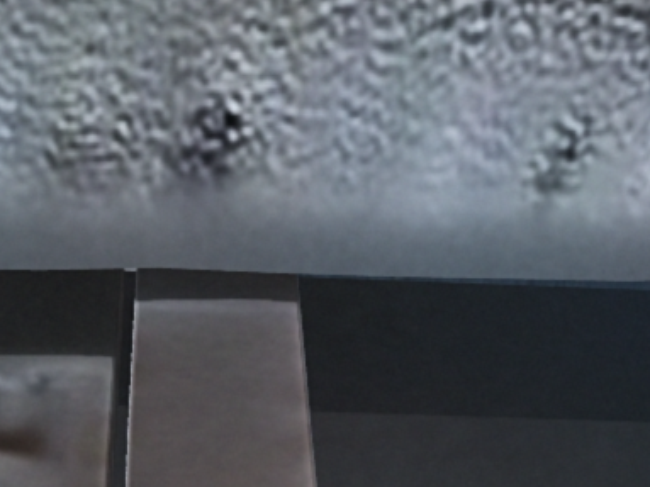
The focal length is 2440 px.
[request] What's the spatial distance between the surface at (277,274) and the surface at (262,380)?
[reply] They're about 4.0 centimetres apart.
[request] Find the distance between the surface at (212,384) and the camera.
[reply] The surface at (212,384) sits about 39.6 centimetres away.
[request] need distance the surface at (212,384) to the surface at (246,399)
[reply] 0.7 centimetres or so.
[request] How far into the scene is the surface at (277,274), counting from the camera?
[reply] Its depth is about 43.4 centimetres.
[request] Is distance camera to the surface at (246,399) smaller than 20 centimetres? Return a boolean.
[reply] False
[request] distance camera the surface at (262,380)
[reply] About 39.8 centimetres.
[request] I want to know how far the surface at (297,362) is from the camera.
[reply] Maybe 40.4 centimetres.
